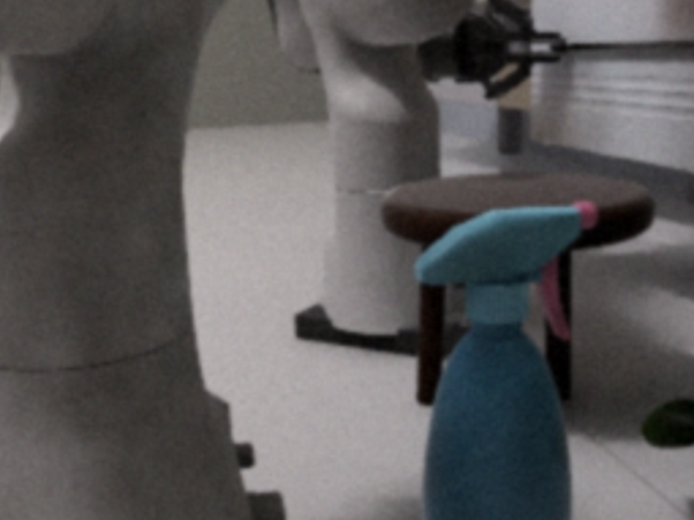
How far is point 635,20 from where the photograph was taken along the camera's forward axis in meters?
0.86

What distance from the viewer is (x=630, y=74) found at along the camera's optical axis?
0.88 m

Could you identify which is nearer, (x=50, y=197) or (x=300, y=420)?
(x=50, y=197)

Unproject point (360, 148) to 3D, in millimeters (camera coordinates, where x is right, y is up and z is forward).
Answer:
(13, 107, 817)

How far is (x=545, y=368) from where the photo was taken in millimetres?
446

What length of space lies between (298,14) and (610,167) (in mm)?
1195

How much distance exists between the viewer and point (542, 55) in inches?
39.40

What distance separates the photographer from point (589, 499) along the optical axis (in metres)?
0.56

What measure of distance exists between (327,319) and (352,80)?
0.797 feet

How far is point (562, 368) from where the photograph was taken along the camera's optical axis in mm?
706

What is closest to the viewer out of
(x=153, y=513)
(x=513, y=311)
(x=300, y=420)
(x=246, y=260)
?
(x=153, y=513)

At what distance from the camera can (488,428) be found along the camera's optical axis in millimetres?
432

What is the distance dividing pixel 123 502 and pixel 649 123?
68.0 centimetres

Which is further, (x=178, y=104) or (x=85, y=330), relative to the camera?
(x=178, y=104)

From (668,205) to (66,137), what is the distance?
4.449 ft

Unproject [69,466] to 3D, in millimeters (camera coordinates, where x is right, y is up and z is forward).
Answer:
(-123, -92, 377)

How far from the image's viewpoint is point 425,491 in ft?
1.53
